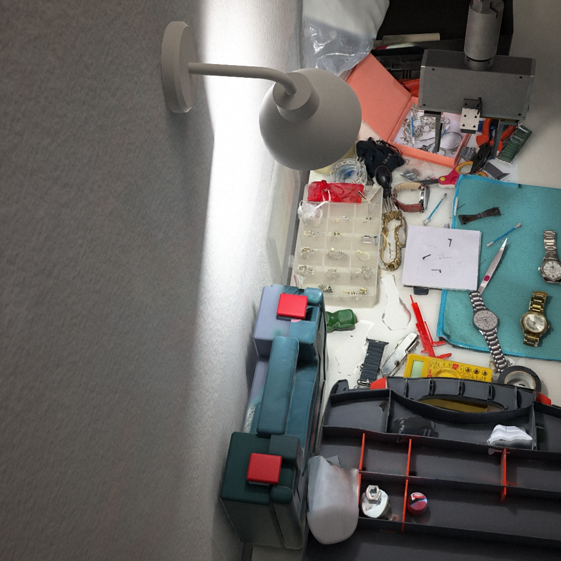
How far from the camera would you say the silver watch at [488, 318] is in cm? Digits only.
123.4
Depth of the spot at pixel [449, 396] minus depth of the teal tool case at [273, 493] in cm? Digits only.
21.0
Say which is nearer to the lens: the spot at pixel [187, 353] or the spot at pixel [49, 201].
spot at pixel [49, 201]
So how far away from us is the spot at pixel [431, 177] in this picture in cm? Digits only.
142.0
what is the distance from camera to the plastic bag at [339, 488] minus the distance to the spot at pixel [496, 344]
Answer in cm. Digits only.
-19.3
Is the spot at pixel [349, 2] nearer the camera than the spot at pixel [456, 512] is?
No
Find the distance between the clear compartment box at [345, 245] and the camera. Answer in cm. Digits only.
133.6
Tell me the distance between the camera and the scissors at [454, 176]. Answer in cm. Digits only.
140.8
